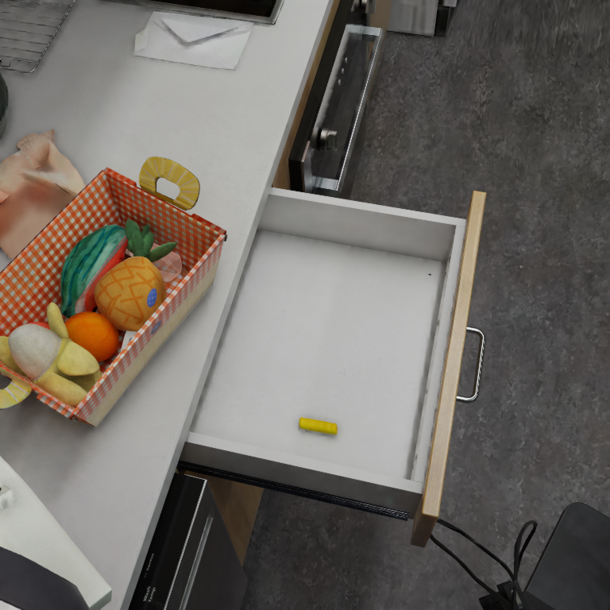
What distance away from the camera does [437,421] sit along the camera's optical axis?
33.13 inches

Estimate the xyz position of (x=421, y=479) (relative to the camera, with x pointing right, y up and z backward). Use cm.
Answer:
(13.2, -19.8, -83.8)

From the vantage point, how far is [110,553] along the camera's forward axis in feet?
2.435

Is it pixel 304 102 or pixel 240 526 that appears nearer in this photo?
pixel 304 102

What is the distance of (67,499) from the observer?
77.1cm

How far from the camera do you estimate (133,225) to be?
877 millimetres

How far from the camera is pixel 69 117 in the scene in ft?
3.442

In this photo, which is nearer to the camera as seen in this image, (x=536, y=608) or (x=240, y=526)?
(x=536, y=608)

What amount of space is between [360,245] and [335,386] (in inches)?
9.10

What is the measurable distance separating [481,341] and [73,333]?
0.513 metres

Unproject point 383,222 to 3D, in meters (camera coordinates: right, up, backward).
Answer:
(0.111, 0.117, -1.048)

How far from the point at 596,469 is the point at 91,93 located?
4.304 feet

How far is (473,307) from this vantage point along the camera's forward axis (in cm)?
187.2

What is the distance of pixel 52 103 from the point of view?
1.064m

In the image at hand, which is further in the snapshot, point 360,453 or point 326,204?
point 326,204

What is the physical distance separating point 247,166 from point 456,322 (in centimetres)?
34.6

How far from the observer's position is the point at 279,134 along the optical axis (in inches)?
40.15
